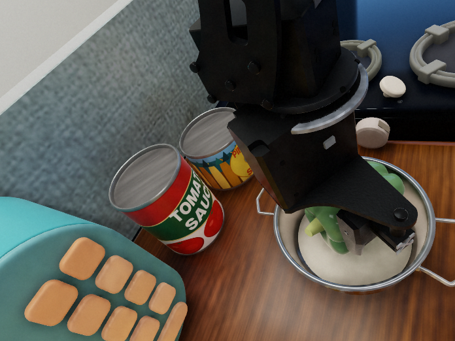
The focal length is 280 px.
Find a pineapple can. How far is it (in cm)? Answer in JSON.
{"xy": [233, 174], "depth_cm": 27.0}
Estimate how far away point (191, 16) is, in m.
0.345
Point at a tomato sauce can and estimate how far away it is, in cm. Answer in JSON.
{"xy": [169, 215], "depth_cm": 21.1}
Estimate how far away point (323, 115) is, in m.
0.100
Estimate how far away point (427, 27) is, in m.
0.286
